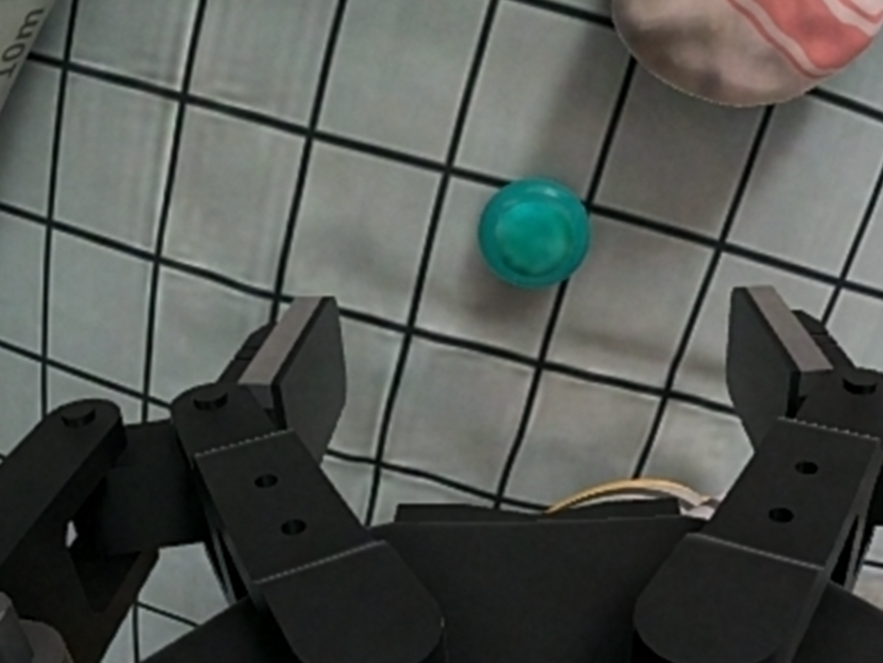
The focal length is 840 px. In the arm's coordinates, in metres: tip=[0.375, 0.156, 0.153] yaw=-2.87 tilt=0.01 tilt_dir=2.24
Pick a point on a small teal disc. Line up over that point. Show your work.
Small teal disc: at (542, 254)
Where the gripper would land: (532, 234)
Error right in the picture ~ 0.003 m
Error up in the picture ~ -0.006 m
Picture right, in the arm's axes = (cos(yaw), sin(yaw)) = (cos(-2.87), sin(-2.87)) = (-0.963, -0.268)
Picture up, in the arm's axes = (-sin(yaw), cos(yaw)) = (0.268, -0.963)
Move = error right * picture right + error up * picture up = 0.003 * (-0.963, -0.268) + (-0.006) * (0.268, -0.963) = (-0.004, 0.005) m
Goal = tip + move = (0.375, 0.156) + (-0.004, 0.005) = (0.371, 0.161) m
Distance to move = sqrt((-0.004)**2 + 0.005**2) = 0.006 m
Lined up already (within 0.02 m)? 0.006 < 0.02, so yes
